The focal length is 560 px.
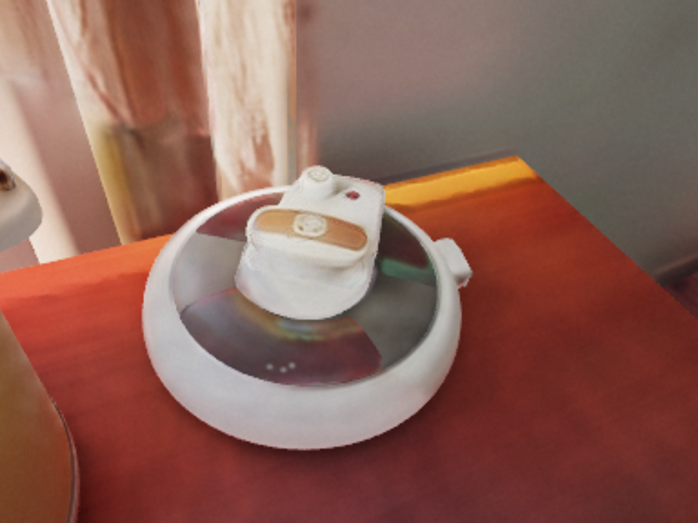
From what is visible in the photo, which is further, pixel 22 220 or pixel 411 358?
pixel 411 358

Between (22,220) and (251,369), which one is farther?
(251,369)

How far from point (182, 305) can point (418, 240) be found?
0.688 ft

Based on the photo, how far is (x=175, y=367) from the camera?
39.6 centimetres

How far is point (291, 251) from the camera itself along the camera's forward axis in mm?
407

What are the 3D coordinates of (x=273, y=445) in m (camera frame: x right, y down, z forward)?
(-0.053, 0.129, 0.390)

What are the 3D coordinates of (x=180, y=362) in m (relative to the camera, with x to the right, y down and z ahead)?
(-0.118, 0.071, 0.396)

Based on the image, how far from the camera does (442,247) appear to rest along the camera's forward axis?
50.8cm

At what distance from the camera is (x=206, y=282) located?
0.431 metres

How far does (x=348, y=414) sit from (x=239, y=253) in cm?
15.9

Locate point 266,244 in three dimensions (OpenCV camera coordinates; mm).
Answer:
(-60, -13, 409)

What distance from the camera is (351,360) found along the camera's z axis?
39.6 centimetres

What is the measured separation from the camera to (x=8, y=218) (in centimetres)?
25.0

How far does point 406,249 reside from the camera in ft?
1.571

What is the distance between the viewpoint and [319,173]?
0.468 m

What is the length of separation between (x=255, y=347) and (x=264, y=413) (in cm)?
4.6

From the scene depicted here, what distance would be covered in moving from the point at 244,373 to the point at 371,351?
0.091 metres

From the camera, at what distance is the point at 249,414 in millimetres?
378

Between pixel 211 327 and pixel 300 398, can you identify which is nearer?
pixel 300 398

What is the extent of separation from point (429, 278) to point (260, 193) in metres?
0.178

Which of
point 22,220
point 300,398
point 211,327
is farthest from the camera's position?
point 211,327

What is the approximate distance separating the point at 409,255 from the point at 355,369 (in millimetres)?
125

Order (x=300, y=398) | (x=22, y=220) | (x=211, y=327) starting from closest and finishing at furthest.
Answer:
(x=22, y=220)
(x=300, y=398)
(x=211, y=327)
